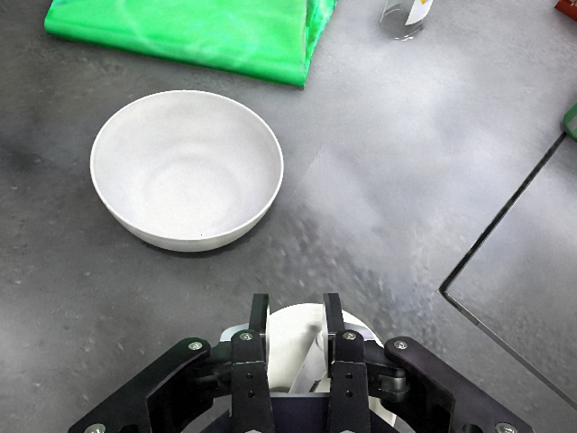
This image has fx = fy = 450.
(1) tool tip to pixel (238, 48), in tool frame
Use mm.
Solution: Left: 66 millimeters, up: 146 millimeters, forward: 405 millimeters
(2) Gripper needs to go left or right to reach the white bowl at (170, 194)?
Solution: Left
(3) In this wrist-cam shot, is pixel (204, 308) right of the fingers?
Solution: Nope
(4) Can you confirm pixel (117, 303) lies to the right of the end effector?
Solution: Nope
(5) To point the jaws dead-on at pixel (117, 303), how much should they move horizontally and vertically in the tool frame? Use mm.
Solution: Left: 154 millimeters, down: 80 millimeters
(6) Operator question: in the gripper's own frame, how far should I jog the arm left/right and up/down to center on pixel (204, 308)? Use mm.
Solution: Left: 80 millimeters, down: 89 millimeters
